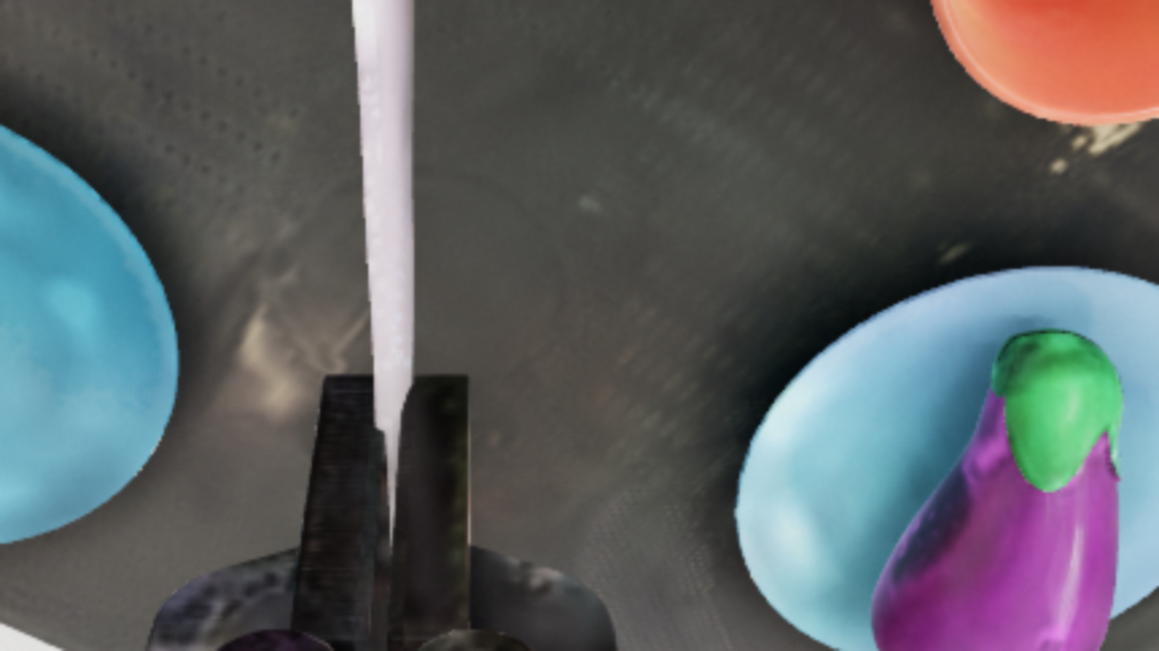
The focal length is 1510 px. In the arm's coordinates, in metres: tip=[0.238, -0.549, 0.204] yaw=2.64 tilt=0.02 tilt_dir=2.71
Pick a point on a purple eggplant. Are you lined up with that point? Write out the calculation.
Purple eggplant: pixel (998, 542)
Where the gripper would land: (412, 26)
Gap right in the image ~ 0.103 m
Gap up in the image ~ -0.082 m
Image right, in the arm's axes = (cos(yaw), sin(yaw)) = (cos(2.64), sin(2.64)) = (-0.877, 0.481)
Image up, in the arm's axes = (-sin(yaw), cos(yaw)) = (-0.481, -0.877)
Move = gap right * image right + gap up * image up = 0.103 * (-0.877, 0.481) + (-0.082) * (-0.481, -0.877) = (-0.051, 0.121) m
Goal = tip + move = (0.238, -0.549) + (-0.051, 0.121) = (0.187, -0.428) m
Distance to move = sqrt((-0.051)**2 + 0.121**2) = 0.131 m
Lined up (within 0.02 m)? 0.131 >= 0.02, so no
